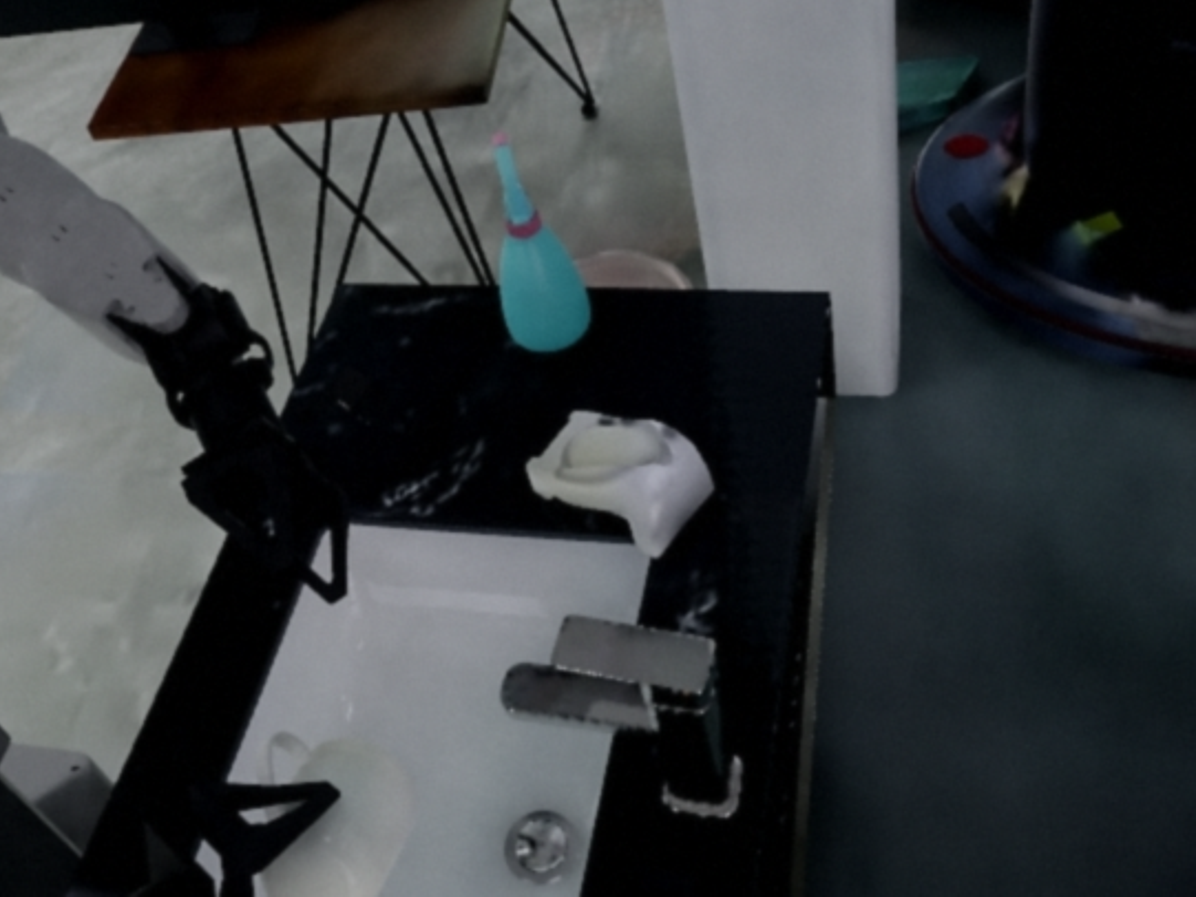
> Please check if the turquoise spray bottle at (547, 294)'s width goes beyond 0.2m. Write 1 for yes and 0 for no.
0
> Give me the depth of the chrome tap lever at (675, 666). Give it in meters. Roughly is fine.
The z-distance from the camera to the chrome tap lever at (675, 666) is 0.85m.
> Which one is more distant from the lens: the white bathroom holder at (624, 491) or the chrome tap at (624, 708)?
Depth comparison of the white bathroom holder at (624, 491) and the chrome tap at (624, 708): the farther is the white bathroom holder.
